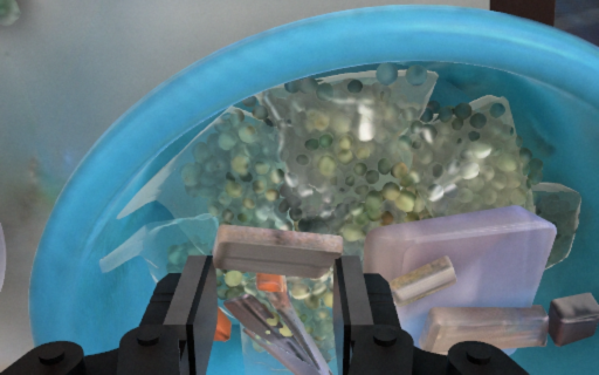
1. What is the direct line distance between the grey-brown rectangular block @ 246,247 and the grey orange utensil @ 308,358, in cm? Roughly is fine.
14 cm.
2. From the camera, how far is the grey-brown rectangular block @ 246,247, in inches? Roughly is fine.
7 in.
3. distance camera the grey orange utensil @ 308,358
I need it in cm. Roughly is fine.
29 cm.
